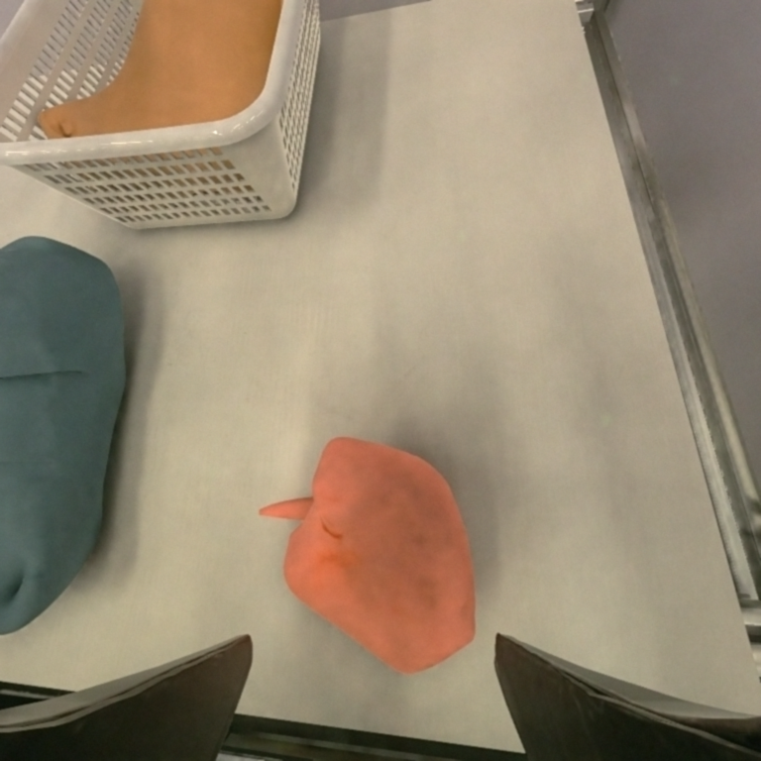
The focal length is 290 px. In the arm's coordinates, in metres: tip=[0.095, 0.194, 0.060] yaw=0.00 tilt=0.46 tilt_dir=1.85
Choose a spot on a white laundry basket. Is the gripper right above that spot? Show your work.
White laundry basket: at (278, 119)
Spot straight below the gripper: (386, 582)
Offset right in the image ≈ -0.077 m
Offset up in the image ≈ 0.299 m
Image right, in the arm's axes = (cos(yaw), sin(yaw)) = (cos(0.00), sin(0.00)) = (1.000, 0.000)
Image up, in the arm's axes = (-sin(yaw), cos(yaw)) = (0.000, 1.000)
Move = offset right × image right + offset up × image up = -0.077 × (1.000, 0.000) + 0.299 × (0.000, 1.000) = (-0.077, 0.299) m
Target = tip + move = (0.095, 0.194) + (-0.077, 0.299) = (0.018, 0.493) m
Distance to move = √((-0.077)² + 0.299²) = 0.309 m
Lined up (within 0.02 m)? 0.309 ≥ 0.02, so no
